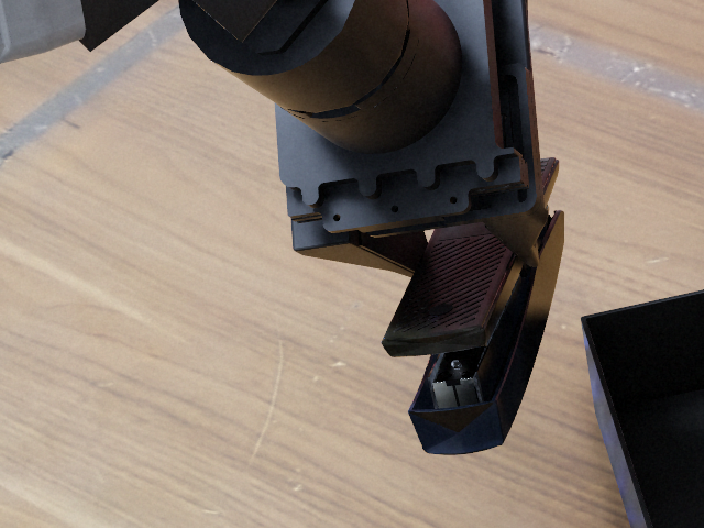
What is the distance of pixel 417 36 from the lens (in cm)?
86.0

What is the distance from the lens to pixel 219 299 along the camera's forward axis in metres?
1.228

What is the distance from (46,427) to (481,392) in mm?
297

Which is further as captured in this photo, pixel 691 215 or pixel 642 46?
pixel 642 46

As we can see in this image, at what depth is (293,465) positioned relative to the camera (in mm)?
1138

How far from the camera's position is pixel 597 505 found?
109.2 cm

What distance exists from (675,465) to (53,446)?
264mm

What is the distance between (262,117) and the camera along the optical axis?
1327mm

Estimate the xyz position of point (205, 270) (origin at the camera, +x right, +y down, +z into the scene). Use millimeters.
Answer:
(-66, 3, 1245)

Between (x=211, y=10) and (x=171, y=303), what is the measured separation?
0.467m

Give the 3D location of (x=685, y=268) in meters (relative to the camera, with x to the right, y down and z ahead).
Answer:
(0.142, 0.002, 1.191)

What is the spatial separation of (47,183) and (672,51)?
0.301 metres

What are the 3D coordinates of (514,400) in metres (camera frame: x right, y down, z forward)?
(0.056, 0.047, 0.958)

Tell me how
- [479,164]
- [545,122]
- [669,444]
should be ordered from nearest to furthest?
[479,164], [669,444], [545,122]

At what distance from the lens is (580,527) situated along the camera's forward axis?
1084 millimetres

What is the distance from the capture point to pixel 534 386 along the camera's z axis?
1150 mm

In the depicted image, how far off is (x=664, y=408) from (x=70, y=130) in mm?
364

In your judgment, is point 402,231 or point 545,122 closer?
point 402,231

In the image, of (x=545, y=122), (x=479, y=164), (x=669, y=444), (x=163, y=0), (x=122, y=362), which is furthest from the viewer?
(x=163, y=0)

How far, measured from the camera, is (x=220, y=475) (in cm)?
114.1

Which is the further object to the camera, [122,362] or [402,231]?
[122,362]

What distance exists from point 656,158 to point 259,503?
10.19 inches

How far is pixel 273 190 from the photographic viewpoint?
50.44 inches
